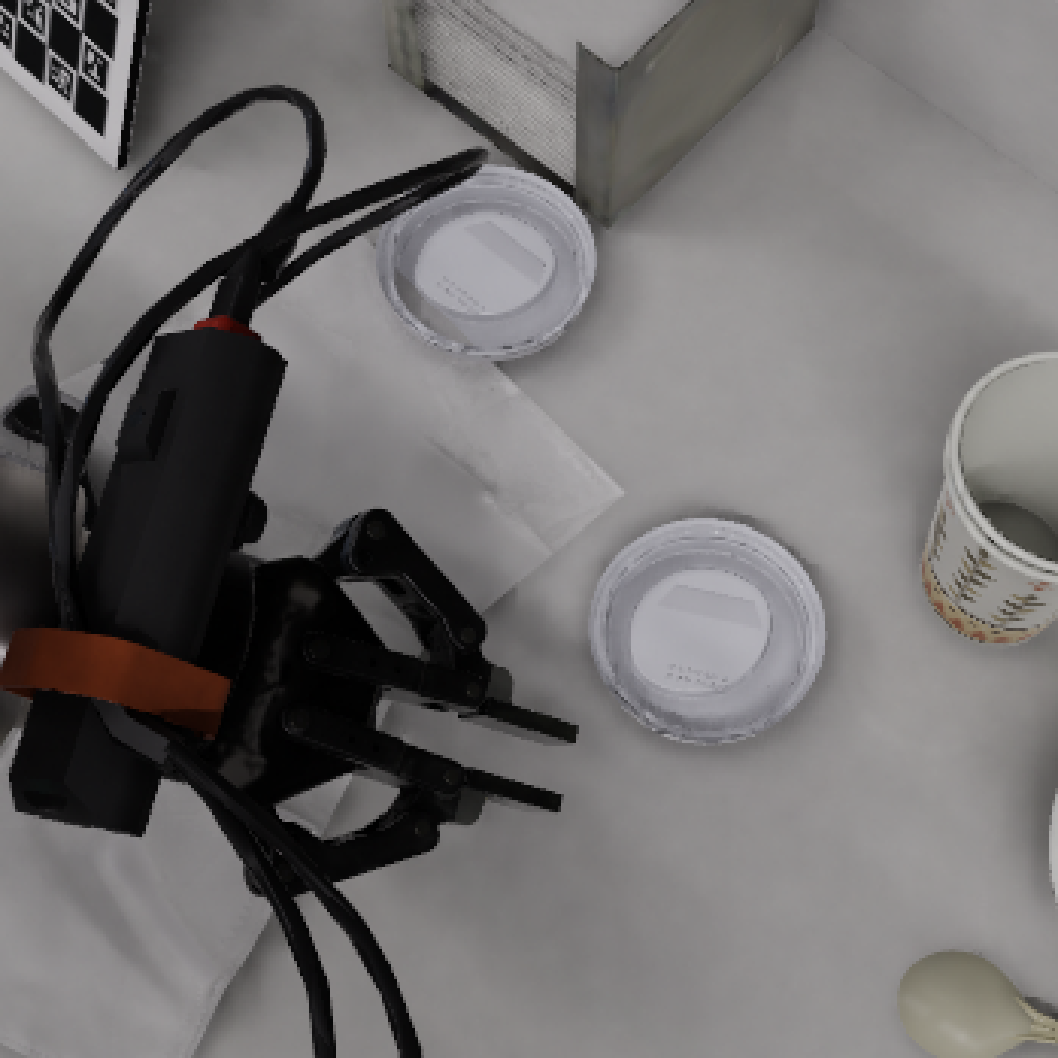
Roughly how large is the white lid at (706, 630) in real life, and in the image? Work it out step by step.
Actual size: about 9.7 cm
Opposite edges: (624, 548), (787, 712)
Size in pixels = sqrt((787 - 624)^2 + (712 - 548)^2) = 231 px
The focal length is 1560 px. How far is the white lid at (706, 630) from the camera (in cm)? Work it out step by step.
Depth = focal length * actual size / size in pixels = 1560 * 9.7 / 231 = 65.5 cm
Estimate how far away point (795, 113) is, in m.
0.76
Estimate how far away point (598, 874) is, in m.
0.62
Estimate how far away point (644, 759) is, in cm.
64.0
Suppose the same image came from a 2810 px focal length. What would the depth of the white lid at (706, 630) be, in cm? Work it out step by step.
Depth = focal length * actual size / size in pixels = 2810 * 9.7 / 231 = 118.0 cm
